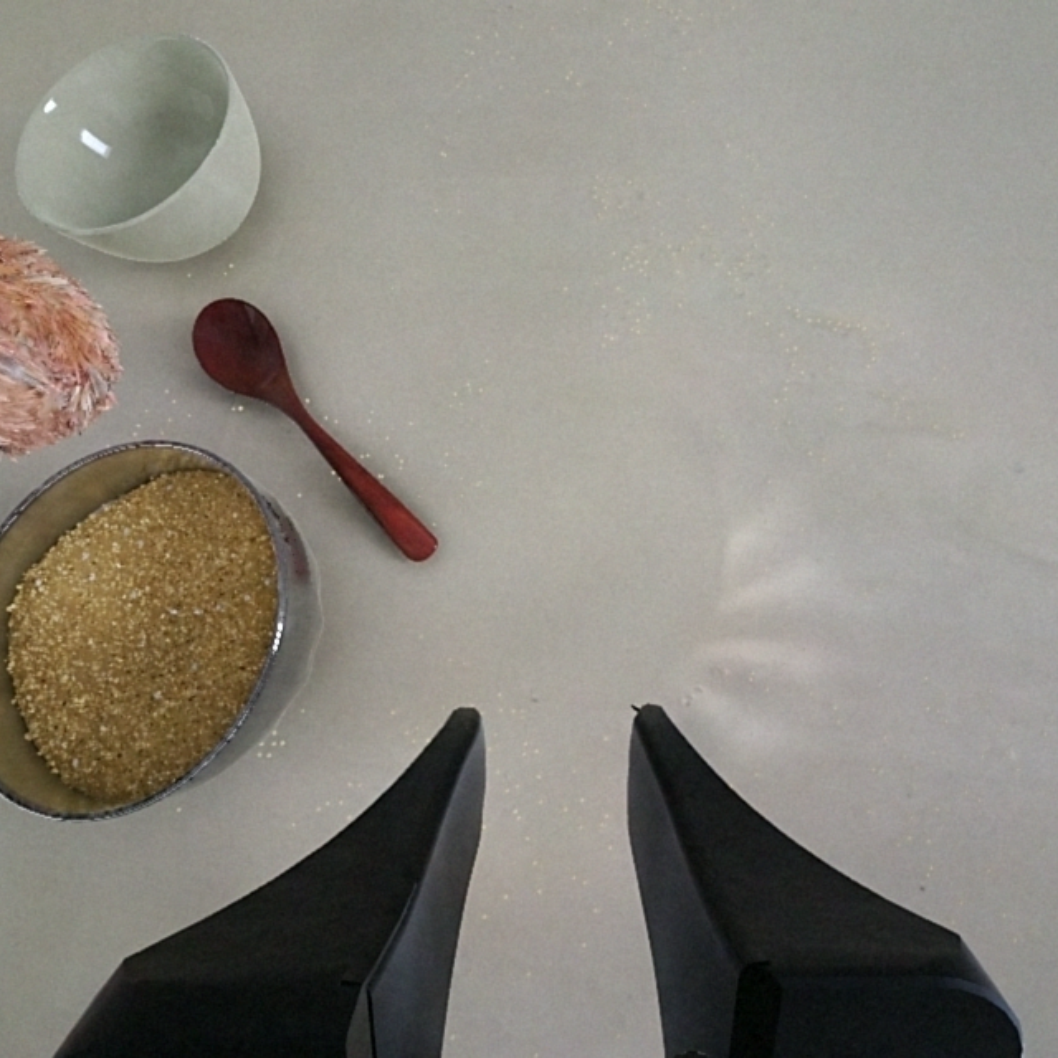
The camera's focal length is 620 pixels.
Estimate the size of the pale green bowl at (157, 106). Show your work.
Physical size: about 12.0 cm
Opposite edges: (29, 211), (246, 103)
Size in pixels = sqrt((246 - 29)^2 + (211 - 103)^2) = 242 px
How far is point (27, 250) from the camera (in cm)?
16.6
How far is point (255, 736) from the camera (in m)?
0.224
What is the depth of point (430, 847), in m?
0.077
